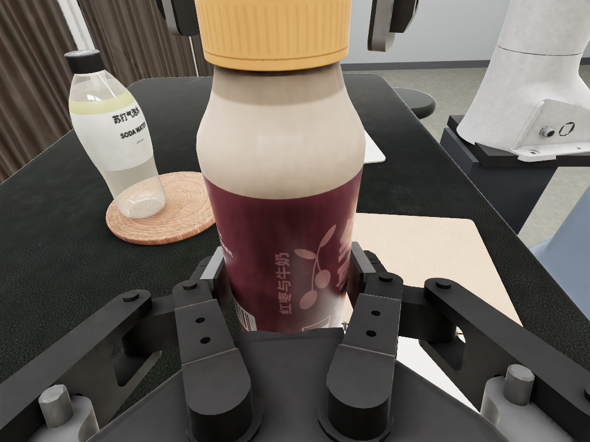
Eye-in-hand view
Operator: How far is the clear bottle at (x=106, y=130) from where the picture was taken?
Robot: approximately 30.6 centimetres
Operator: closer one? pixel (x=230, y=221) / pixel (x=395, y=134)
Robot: pixel (x=230, y=221)
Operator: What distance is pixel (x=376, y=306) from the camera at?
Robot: approximately 8.7 centimetres
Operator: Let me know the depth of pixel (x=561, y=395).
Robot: approximately 6.3 centimetres
